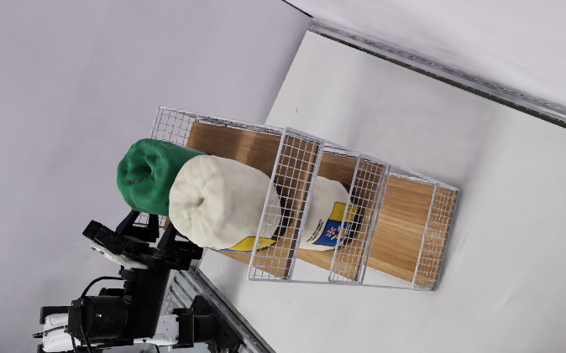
[request] In this image, is the shelf at 416,251 over 600 mm away from the camera?
[reply] Yes.
[request] Along the viewing direction, how far away is the spot at 409,280 in mm?
[reply] 1053 mm.
[request] Taking 500 mm as the threshold, is the spot at 395,321 beyond it from the camera?
[reply] Yes.
[request] Which has more distance from the camera: the spot at 526,224 or the spot at 308,267?
[reply] The spot at 308,267.
